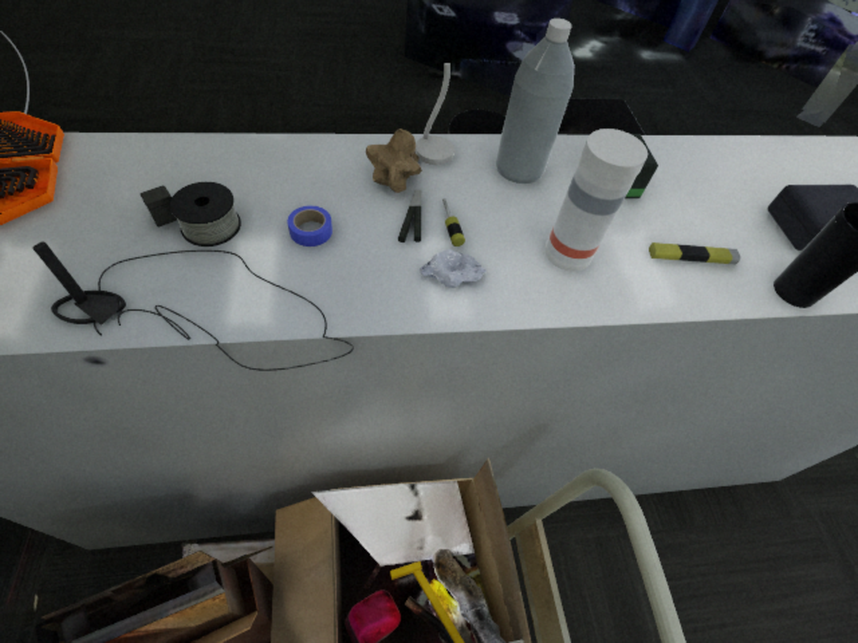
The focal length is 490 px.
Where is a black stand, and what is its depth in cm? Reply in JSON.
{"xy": [91, 306], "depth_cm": 63.8}
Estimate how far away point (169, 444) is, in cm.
88.2
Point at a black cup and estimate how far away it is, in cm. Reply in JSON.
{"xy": [837, 248], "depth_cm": 67.3}
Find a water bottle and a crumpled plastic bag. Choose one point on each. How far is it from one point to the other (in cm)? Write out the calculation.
Water bottle: pixel (530, 157), depth ≈ 82.9 cm
Crumpled plastic bag: pixel (461, 265), depth ≈ 74.1 cm
Offset in the image plane ≈ 22.9 cm
Depth offset = 82.9 - 74.1 = 8.8 cm
Straight-line distance = sqrt(offset in the image plane^2 + depth offset^2) = sqrt(22.9^2 + 8.8^2) = 24.5 cm
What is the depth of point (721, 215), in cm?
87.6
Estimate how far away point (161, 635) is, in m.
0.844
